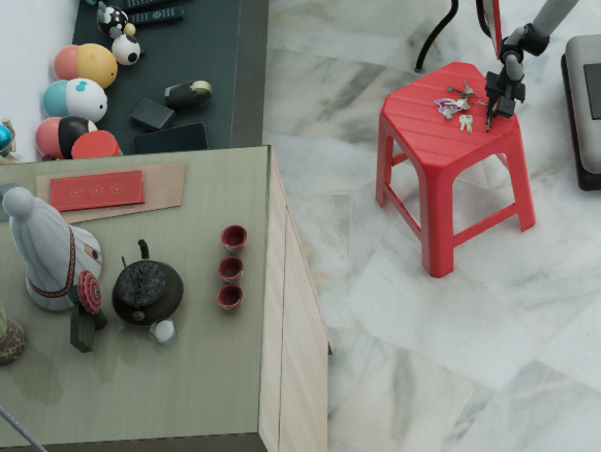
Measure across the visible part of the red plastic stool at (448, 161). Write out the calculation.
True size ~ 45.2 cm
Opposite edges: (406, 85), (486, 229)
Size in pixels = sqrt((486 - 406)**2 + (229 - 85)**2) = 165 px
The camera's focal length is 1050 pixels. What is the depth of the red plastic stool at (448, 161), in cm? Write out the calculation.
Distance = focal length * true size / size in pixels = 1050 * 45.2 / 165 = 287.6 cm
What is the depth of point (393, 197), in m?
2.924
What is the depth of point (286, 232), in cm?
219.7
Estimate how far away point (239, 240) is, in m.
1.948
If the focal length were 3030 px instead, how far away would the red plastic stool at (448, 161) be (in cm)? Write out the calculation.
Distance = focal length * true size / size in pixels = 3030 * 45.2 / 165 = 830.0 cm
